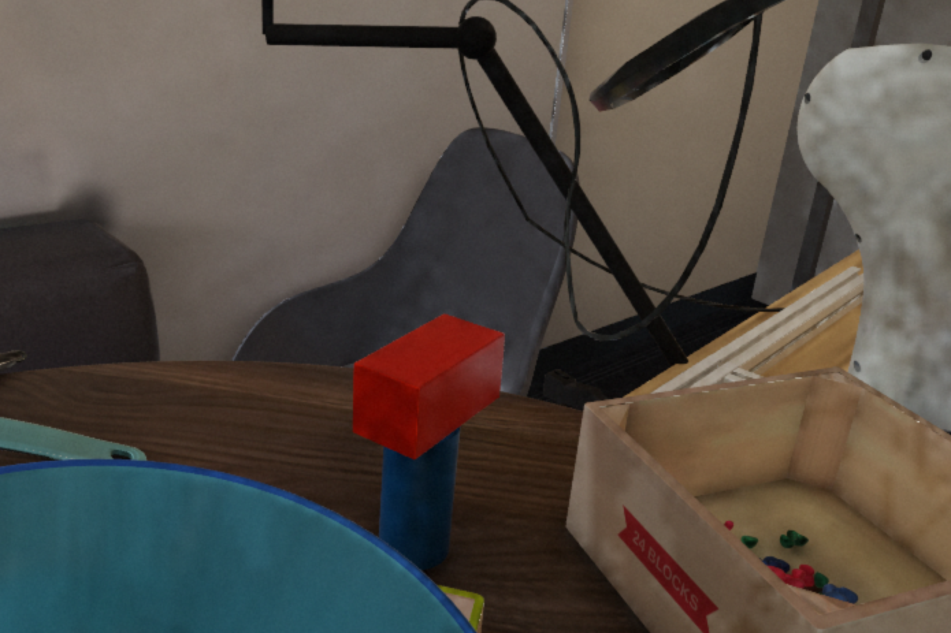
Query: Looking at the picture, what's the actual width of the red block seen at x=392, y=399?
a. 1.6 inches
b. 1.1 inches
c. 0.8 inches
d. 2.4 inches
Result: a
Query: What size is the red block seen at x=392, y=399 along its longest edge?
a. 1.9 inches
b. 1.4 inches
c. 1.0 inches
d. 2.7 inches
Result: d
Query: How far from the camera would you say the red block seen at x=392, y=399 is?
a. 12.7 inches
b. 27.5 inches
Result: a
